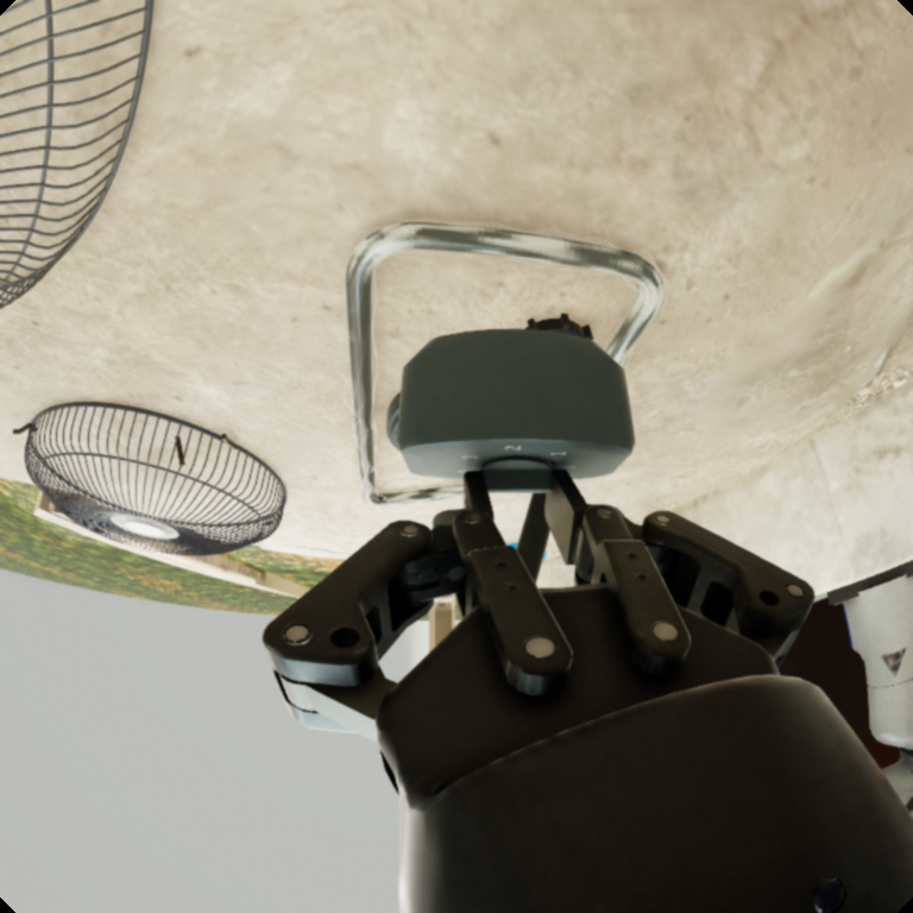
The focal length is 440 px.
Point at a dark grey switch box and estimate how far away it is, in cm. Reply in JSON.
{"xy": [522, 392], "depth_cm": 14.9}
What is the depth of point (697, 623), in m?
0.082
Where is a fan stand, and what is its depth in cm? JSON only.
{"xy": [342, 295], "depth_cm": 19.9}
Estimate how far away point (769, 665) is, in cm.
6.7
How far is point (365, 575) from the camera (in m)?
0.099
